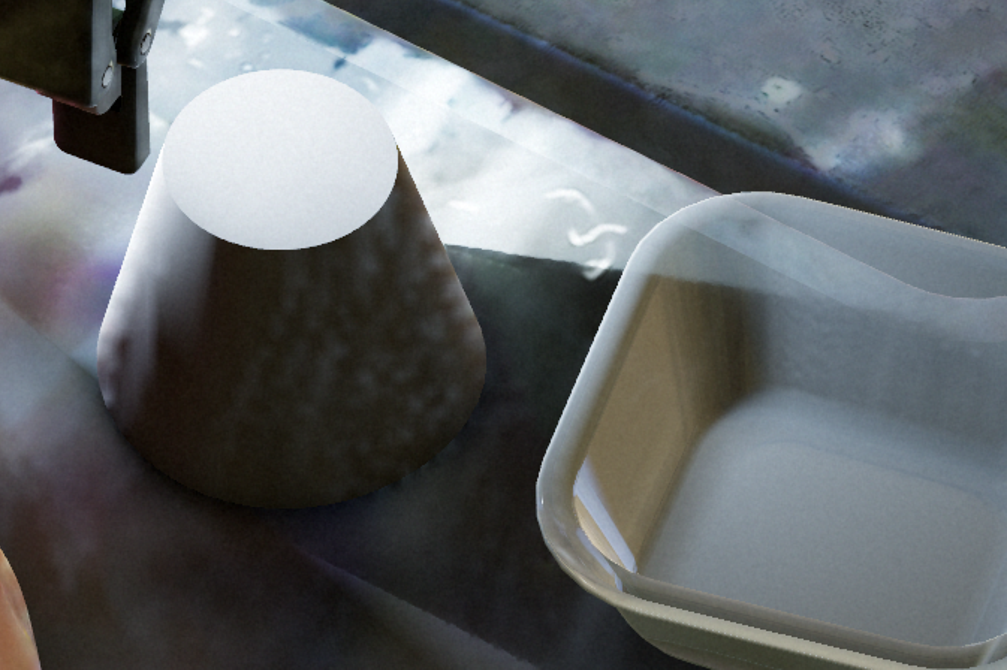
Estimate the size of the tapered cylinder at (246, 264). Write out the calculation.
Real size ≈ 10.2 cm
Endpoints: (179, 115), (353, 498)
Size in the image = √((353 - 179)² + (498 - 115)²) = 421 px
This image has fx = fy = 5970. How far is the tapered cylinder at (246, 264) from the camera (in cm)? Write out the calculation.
Depth = focal length × real size / size in the image = 5970 × 10.2 / 421 = 144.6 cm
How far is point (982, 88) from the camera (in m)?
1.666
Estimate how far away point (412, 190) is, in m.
1.417
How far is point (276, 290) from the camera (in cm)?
139.6
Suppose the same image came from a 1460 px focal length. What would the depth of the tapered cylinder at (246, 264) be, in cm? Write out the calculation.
Depth = focal length × real size / size in the image = 1460 × 10.2 / 421 = 35.4 cm
